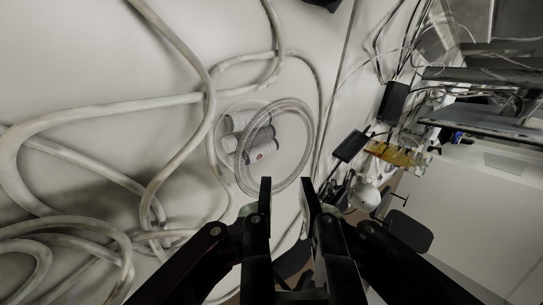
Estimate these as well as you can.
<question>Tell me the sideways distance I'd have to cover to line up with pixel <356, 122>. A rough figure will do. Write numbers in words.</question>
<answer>Right by twenty-three centimetres.</answer>
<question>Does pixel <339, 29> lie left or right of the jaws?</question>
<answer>Right.</answer>
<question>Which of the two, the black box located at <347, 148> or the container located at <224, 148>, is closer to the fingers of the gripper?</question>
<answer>The container.</answer>
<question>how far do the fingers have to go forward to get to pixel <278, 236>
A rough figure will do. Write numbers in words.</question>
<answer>Eighteen centimetres.</answer>
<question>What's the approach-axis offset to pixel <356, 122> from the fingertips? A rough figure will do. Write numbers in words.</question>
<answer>Thirty-six centimetres.</answer>
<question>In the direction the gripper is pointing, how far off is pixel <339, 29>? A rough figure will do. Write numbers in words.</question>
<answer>Twenty-seven centimetres.</answer>
